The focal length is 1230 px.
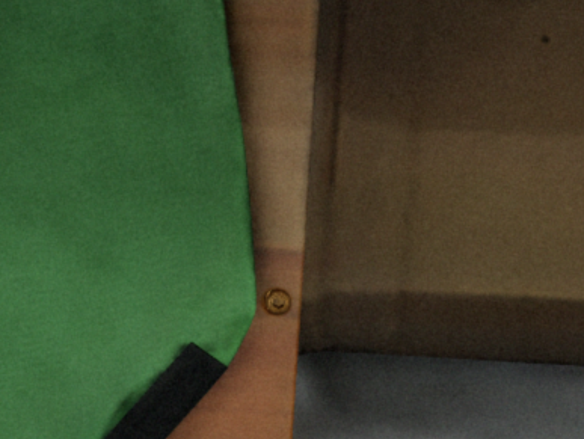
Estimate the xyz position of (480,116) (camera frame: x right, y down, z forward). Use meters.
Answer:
(0.058, -0.031, 0.380)

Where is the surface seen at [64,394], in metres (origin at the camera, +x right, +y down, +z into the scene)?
(-0.057, 0.043, 0.305)

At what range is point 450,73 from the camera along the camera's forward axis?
377 millimetres

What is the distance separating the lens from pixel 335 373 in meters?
0.373

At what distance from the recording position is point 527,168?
384mm

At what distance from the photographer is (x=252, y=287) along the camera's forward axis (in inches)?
11.56

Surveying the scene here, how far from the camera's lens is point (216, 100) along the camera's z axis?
27.9 cm

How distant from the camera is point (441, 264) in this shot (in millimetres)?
386

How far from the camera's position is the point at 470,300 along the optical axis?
387 millimetres

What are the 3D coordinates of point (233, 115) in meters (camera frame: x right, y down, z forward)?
(-0.013, -0.023, 0.281)

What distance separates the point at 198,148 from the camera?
0.284 meters

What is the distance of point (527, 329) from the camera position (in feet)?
1.275
